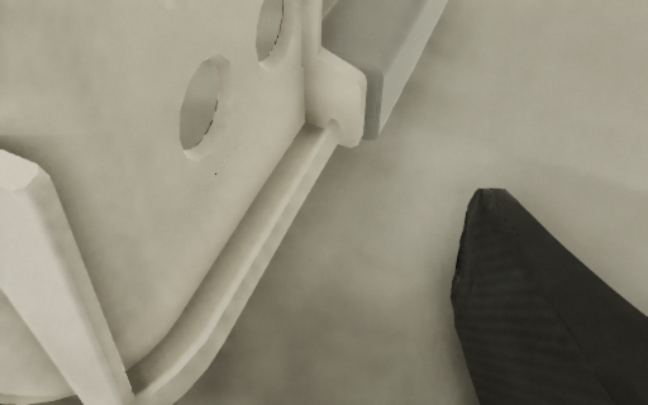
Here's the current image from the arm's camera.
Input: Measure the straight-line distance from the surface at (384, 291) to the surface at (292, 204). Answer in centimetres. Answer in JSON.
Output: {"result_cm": 4.4}
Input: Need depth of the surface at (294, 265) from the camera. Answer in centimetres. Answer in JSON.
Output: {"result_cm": 11.2}
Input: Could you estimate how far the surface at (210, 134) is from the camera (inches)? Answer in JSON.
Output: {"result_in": 2.3}
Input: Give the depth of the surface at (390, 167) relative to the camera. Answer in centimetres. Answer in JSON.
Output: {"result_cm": 12.1}
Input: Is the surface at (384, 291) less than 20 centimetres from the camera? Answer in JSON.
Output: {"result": true}
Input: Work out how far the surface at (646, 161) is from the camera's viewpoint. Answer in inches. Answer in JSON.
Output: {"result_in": 4.8}
